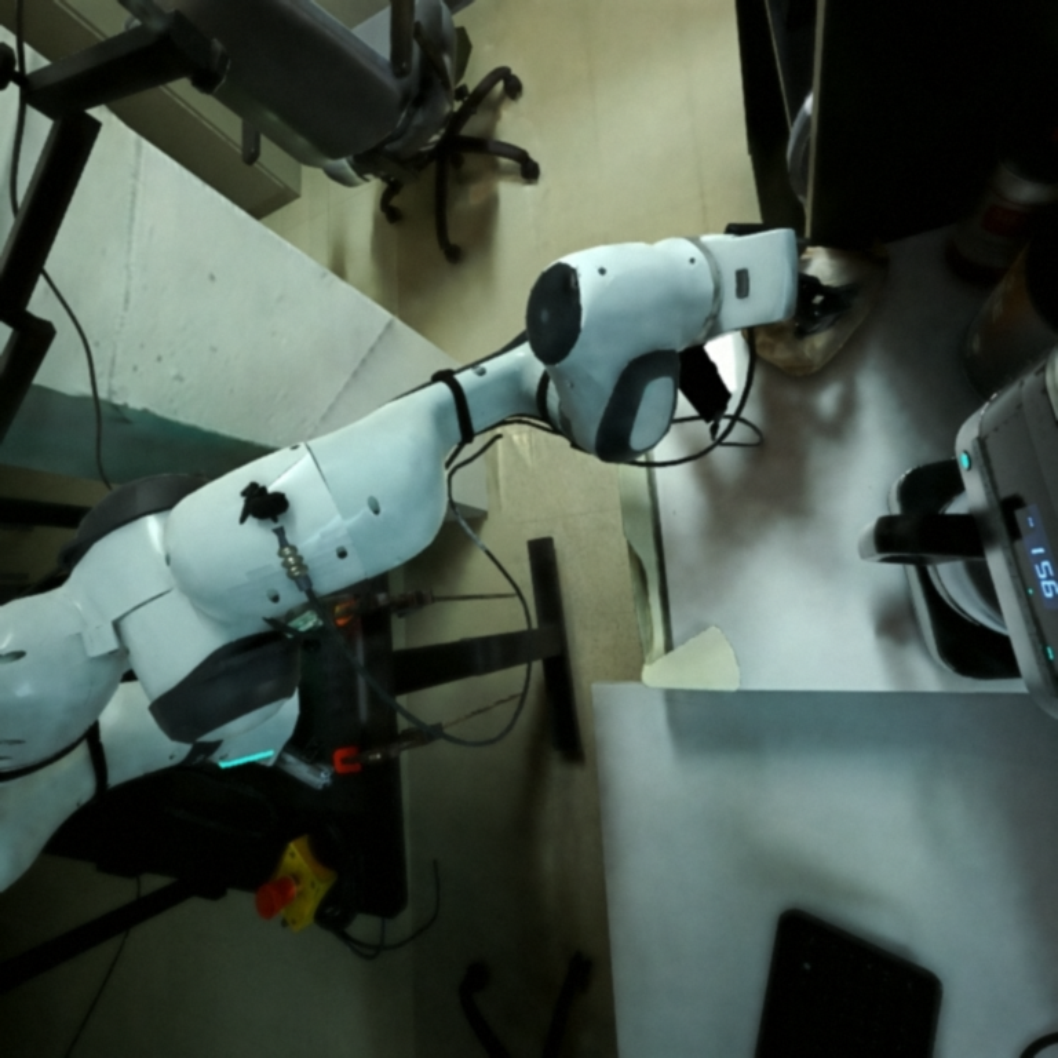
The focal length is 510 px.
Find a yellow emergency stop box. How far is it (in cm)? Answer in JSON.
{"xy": [298, 879], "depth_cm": 68.7}
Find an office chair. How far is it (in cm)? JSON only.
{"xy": [375, 99], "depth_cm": 123.9}
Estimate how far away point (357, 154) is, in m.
1.426
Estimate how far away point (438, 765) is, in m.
1.708
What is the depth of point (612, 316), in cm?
36.8
